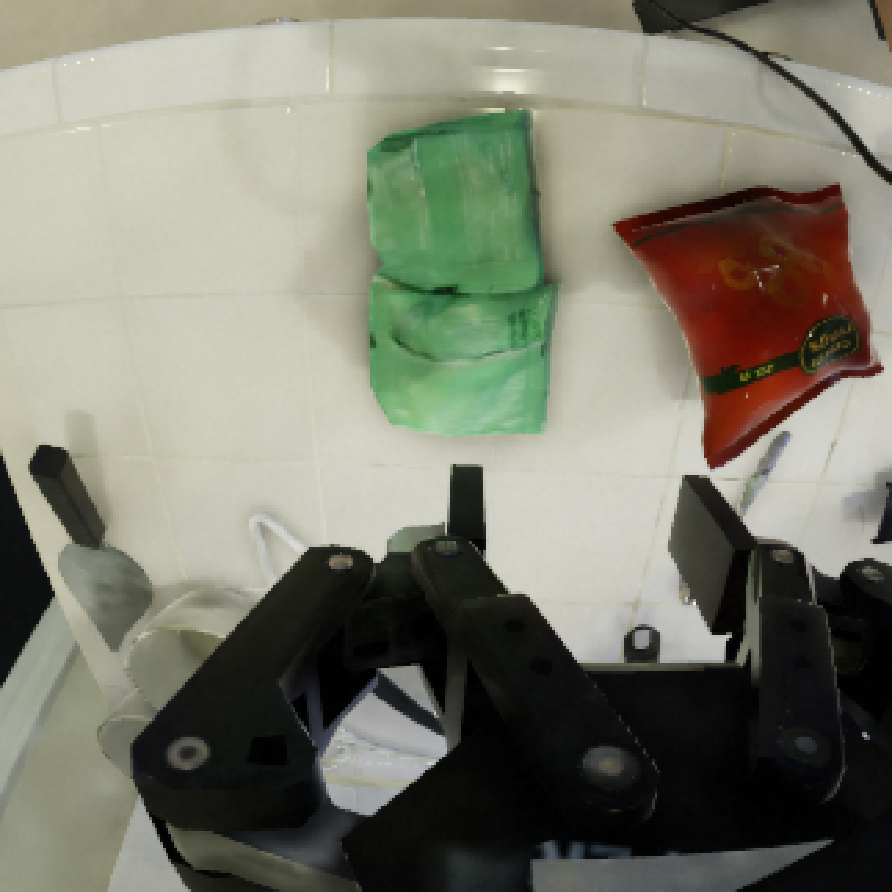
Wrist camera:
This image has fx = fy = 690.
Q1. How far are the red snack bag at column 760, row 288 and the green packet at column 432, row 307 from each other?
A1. ~0.163 metres.

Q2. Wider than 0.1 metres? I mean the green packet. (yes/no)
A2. No.

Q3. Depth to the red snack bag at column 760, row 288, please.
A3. ~0.288 metres.

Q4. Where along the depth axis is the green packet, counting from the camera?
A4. ~0.348 metres.

